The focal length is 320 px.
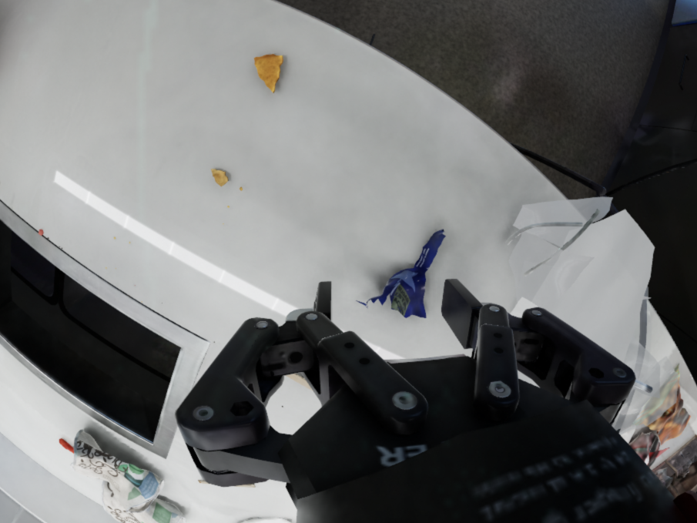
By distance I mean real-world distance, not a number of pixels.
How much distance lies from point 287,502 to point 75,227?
338 millimetres

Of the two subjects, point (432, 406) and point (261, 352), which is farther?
point (261, 352)

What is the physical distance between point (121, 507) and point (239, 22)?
1.697 ft

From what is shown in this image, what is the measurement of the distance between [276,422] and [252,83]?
236 mm

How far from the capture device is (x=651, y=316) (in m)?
0.22

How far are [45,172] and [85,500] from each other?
1.922 feet

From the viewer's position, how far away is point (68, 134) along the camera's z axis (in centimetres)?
14.0

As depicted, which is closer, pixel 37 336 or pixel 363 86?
pixel 363 86

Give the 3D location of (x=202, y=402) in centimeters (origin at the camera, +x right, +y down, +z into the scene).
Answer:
(-3.7, 3.6, 7.0)

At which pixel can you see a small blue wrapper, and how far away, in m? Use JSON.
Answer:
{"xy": [403, 301], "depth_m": 0.180}

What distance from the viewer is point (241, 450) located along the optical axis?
0.218ft

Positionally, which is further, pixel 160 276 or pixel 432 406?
pixel 160 276

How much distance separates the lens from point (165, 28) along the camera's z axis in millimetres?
124

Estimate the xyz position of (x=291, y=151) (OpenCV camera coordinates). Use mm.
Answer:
(-29, -57, 157)

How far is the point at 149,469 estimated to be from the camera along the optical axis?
263mm

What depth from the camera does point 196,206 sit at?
6.46 inches

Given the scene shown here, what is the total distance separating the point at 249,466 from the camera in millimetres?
66

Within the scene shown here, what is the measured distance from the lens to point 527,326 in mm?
117

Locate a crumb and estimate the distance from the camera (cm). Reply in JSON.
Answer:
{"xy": [269, 75], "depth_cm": 13.9}

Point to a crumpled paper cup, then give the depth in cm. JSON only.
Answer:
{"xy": [125, 484], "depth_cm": 22.4}
